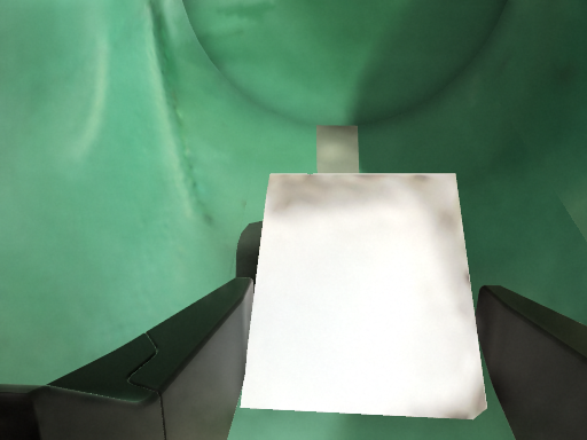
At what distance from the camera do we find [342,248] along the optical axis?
0.355 feet

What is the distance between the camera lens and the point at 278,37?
0.246 metres

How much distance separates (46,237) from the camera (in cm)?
12.7

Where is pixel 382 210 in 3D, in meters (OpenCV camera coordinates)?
(0.020, -0.002, 0.111)

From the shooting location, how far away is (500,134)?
0.670 ft

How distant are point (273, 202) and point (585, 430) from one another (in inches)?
2.85

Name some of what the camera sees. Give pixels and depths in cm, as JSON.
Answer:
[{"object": "white rectangular slab", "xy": [337, 324], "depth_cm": 10.3}]

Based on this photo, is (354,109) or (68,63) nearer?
(68,63)

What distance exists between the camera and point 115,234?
0.152 m

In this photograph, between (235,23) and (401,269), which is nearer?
(401,269)

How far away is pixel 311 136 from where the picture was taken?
267 mm

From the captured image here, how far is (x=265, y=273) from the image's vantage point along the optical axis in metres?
0.108

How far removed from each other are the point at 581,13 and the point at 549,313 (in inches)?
5.13

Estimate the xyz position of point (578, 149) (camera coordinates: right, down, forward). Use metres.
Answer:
(0.095, -0.023, 0.162)

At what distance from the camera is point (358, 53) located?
249 mm

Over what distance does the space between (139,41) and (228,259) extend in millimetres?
91

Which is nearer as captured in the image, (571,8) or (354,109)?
(571,8)
